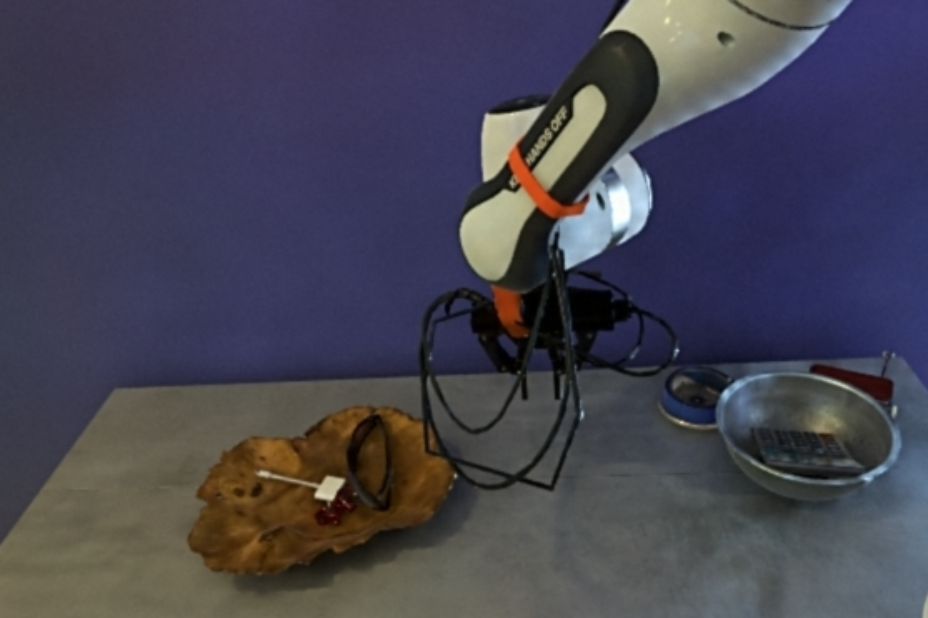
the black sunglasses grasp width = 58 millimetres
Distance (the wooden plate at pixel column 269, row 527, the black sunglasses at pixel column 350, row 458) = 126 millimetres
